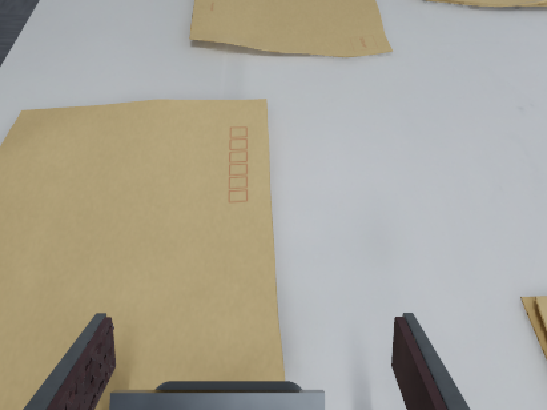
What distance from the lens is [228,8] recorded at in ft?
1.52

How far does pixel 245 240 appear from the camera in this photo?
292 mm

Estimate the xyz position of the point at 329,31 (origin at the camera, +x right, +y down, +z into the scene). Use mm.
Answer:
(46, -143, 452)

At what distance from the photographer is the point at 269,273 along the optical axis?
27.8cm

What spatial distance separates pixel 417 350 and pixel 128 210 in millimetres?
187

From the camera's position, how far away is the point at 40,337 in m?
0.24

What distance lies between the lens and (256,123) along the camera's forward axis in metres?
0.35

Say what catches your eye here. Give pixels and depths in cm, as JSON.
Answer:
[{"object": "tan envelope", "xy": [545, 341], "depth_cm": 26.2}]

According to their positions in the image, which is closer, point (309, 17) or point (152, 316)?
point (152, 316)

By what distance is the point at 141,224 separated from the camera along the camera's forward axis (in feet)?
0.96

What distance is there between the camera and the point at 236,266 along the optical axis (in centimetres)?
28.0

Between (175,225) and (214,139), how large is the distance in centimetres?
6.9

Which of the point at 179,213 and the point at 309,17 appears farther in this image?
the point at 309,17

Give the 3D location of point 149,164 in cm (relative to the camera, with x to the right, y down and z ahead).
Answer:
(-7.3, -2.4, 32.3)

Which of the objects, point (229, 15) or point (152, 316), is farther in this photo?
point (229, 15)

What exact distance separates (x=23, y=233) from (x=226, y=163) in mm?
117

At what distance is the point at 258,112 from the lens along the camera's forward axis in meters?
0.35

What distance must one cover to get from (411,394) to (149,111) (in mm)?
252
